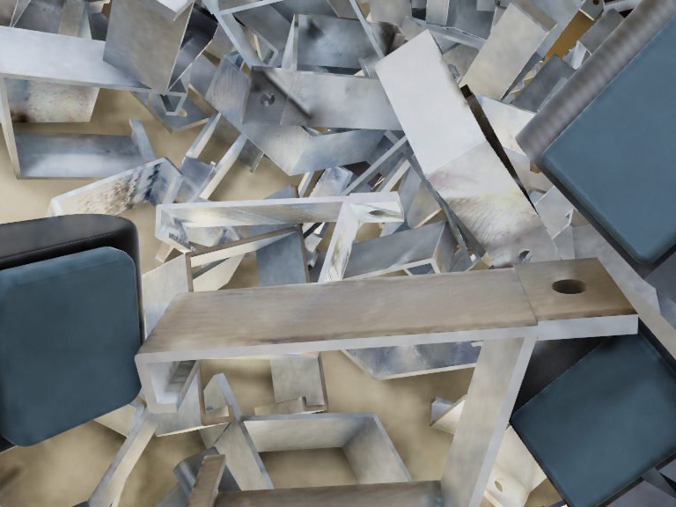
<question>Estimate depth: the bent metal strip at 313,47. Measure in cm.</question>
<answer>25 centimetres</answer>
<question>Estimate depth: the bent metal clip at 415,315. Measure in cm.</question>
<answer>9 centimetres</answer>
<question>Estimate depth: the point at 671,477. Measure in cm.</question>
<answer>9 centimetres</answer>
